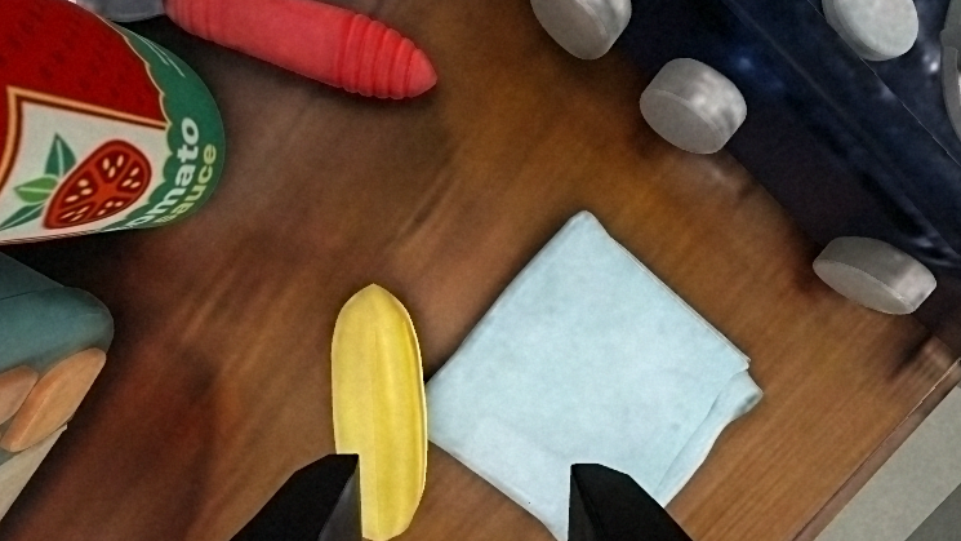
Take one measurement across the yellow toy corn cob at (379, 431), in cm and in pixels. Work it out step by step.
True span ~ 8.6 cm
Endpoints: (374, 284), (384, 540)
Apparent span = sqrt((384 - 374)**2 + (540 - 284)**2) = 256 px
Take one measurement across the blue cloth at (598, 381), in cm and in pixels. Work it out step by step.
True span ~ 10.2 cm
Endpoints: (501, 491), (676, 294)
Apparent span = sqrt((676 - 501)**2 + (491 - 294)**2) = 264 px
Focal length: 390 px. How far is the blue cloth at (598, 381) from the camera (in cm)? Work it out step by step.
Distance from the camera = focal length * true span / apparent span = 390 * 10.2 / 264 = 15.1 cm
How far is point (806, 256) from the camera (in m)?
0.154
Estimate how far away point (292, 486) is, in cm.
7.6
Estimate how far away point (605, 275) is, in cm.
14.0
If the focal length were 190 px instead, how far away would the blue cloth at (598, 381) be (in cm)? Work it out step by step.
Distance from the camera = focal length * true span / apparent span = 190 * 10.2 / 264 = 7.3 cm
